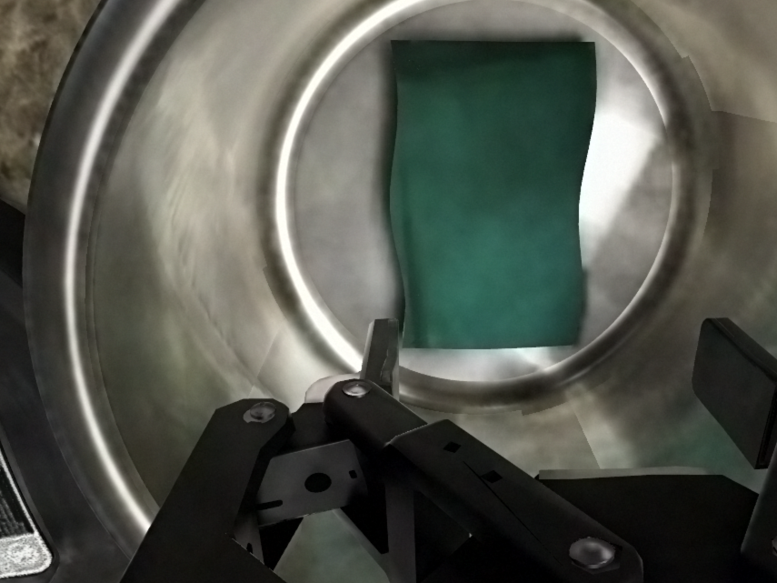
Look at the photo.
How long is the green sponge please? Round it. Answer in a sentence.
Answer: Judging from the image, the green sponge is about 11 cm long.
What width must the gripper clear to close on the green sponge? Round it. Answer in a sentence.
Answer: From the image, the width of the green sponge is estimated at 7 cm.
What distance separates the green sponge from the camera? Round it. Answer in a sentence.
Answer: The green sponge is at a depth of 24 cm.
